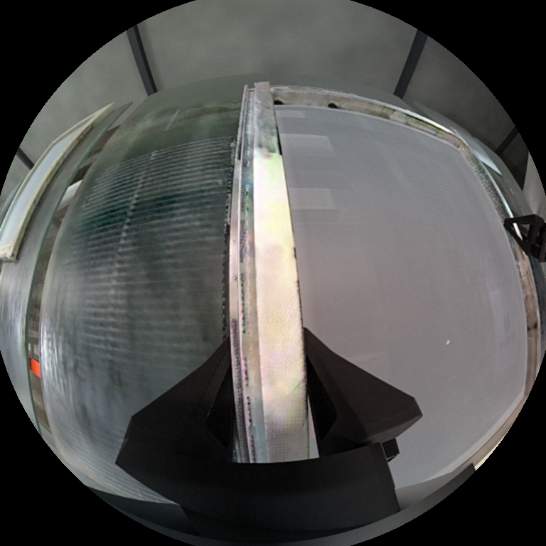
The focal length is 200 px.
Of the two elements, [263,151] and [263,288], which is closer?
[263,288]

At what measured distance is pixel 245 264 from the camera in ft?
0.391

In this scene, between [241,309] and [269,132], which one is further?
[269,132]

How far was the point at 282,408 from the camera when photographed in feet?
0.275

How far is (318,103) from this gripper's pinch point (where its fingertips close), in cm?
30.9

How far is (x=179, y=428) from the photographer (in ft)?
0.118

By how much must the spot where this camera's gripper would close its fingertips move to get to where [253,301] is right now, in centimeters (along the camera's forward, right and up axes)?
(0.2, -0.8, 2.2)

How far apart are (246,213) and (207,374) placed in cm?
10.4

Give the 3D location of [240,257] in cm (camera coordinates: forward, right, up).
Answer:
(12.1, -2.0, 1.0)

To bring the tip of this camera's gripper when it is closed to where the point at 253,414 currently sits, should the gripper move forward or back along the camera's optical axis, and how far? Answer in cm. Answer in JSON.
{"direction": "back", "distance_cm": 1.8}

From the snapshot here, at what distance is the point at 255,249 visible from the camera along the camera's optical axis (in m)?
0.111

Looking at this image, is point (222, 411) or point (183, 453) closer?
point (183, 453)

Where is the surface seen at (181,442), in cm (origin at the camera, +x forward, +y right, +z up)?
(3.2, -2.3, -4.3)

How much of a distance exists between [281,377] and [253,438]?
48 millimetres

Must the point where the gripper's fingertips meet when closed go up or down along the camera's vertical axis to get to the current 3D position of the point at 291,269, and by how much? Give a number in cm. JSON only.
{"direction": "up", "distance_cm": 4.1}

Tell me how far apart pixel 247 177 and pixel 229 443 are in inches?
6.91

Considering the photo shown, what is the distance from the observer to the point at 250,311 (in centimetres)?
11.1

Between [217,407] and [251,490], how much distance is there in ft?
0.213

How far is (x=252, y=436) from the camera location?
0.285 ft

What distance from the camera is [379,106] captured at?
0.191 metres

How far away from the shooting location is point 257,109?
16.4 cm

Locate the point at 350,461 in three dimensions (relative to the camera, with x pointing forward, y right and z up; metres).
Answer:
(0.027, 0.018, -0.043)

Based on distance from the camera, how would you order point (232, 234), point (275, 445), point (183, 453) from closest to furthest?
point (183, 453) → point (275, 445) → point (232, 234)

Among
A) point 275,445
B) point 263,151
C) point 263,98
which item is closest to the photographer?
point 275,445

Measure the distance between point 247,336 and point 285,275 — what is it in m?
0.041

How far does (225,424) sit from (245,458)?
0.032 metres

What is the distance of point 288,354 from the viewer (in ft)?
0.305
